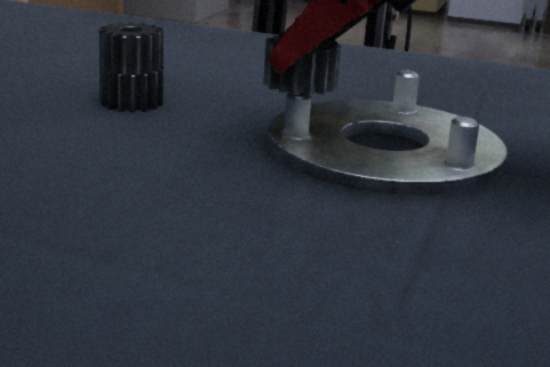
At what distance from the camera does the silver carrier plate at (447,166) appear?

The z-distance from the camera to the silver carrier plate at (447,166) is 448 mm.

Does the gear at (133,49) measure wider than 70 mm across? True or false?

false

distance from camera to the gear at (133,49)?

From where the picture was taken, the gear at (133,49) is about 532 mm away.

